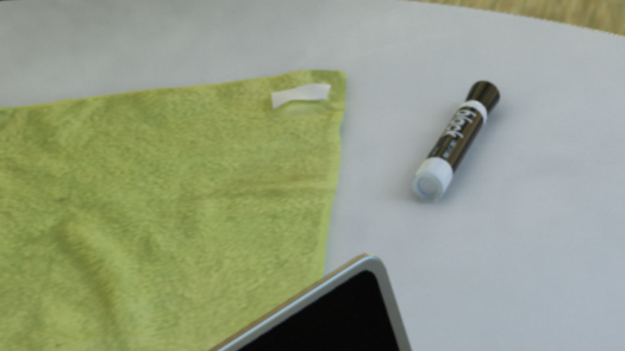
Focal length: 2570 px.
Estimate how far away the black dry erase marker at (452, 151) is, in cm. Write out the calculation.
Real size ≈ 1.8 cm
Edge pixels: (436, 142), (464, 158)
Apparent size = √((464 − 436)² + (158 − 142)²) = 32 px
Distance from the camera = focal length × real size ÷ apparent size = 2570 × 1.8 ÷ 32 = 144.6 cm
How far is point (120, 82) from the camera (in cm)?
161.7
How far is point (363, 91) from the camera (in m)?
1.558
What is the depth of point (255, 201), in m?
1.438
